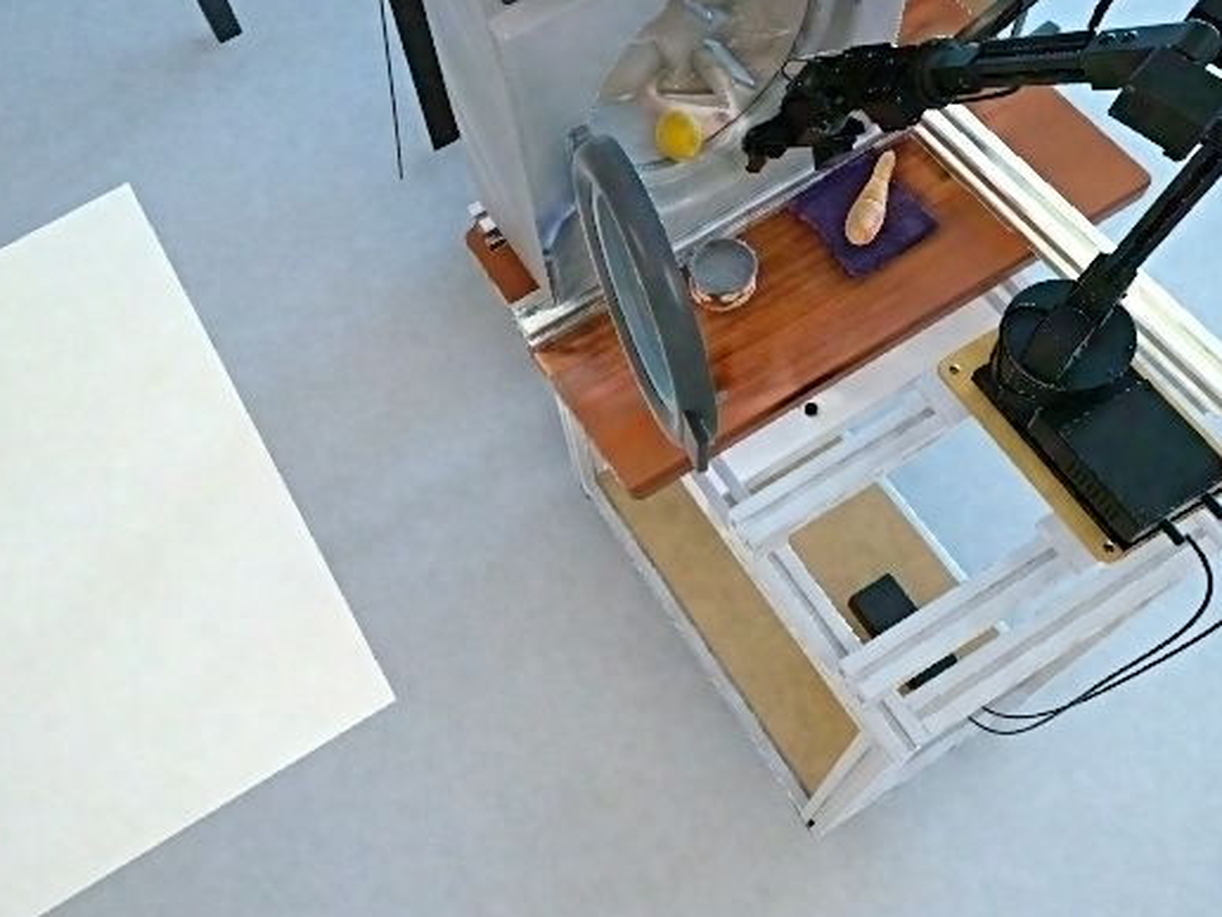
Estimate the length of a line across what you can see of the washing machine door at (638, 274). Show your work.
True span ~ 24.3 cm
Edges: (587, 137), (707, 459)
Span in the image = sqrt((707 - 587)**2 + (459 - 137)**2) = 344 px
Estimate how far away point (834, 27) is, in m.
0.98
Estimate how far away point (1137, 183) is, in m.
1.10
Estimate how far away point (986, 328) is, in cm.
107.3
